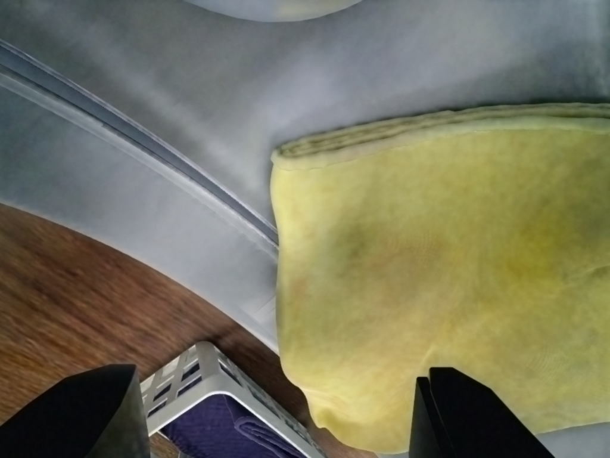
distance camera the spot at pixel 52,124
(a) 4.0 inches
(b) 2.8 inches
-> (b) 2.8 inches
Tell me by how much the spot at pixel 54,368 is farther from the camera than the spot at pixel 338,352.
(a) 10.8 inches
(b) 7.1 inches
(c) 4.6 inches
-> (c) 4.6 inches
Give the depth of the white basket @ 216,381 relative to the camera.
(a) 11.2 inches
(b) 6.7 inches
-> (b) 6.7 inches
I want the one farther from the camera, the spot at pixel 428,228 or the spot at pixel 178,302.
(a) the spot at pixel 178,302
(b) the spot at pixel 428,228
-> (a) the spot at pixel 178,302
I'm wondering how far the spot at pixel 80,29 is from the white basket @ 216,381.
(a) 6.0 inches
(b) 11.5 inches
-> (a) 6.0 inches
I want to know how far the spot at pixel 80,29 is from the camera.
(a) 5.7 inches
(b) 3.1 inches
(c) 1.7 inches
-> (c) 1.7 inches
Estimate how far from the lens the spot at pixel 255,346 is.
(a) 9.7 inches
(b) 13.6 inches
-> (a) 9.7 inches
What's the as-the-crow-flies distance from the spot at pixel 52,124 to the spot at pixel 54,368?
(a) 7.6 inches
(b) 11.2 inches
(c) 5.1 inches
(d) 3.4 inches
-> (a) 7.6 inches
